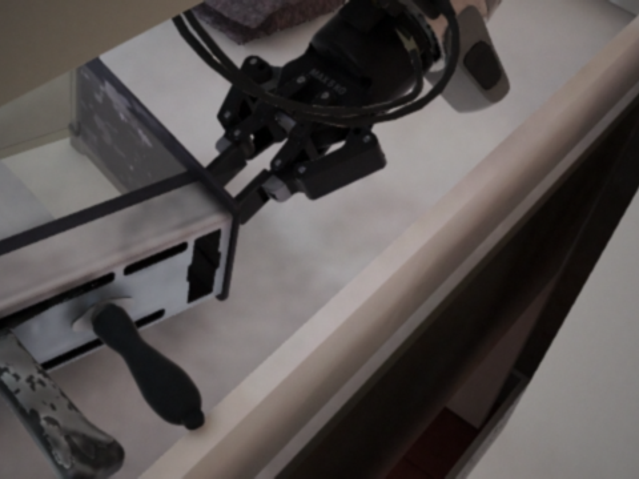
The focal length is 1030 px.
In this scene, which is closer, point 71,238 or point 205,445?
point 205,445

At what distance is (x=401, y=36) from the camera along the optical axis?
0.673 metres

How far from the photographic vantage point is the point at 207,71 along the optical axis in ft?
2.961

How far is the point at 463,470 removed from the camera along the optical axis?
4.958 ft

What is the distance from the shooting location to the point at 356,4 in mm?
691

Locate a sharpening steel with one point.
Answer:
(161, 383)

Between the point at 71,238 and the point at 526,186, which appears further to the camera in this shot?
the point at 526,186

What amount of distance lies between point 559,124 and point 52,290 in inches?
16.96

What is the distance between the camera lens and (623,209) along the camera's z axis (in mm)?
1356

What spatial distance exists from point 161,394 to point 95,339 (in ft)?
0.380

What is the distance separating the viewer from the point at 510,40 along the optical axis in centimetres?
103.2

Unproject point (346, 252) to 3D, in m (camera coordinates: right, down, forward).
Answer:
(0.021, 0.010, 0.780)

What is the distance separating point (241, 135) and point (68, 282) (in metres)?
0.182

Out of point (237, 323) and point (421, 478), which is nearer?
point (237, 323)

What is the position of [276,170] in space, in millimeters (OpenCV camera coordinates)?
(-29, -45, 679)

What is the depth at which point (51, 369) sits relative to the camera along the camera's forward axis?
0.613m

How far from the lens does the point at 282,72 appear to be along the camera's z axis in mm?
724

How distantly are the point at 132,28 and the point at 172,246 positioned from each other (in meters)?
0.387
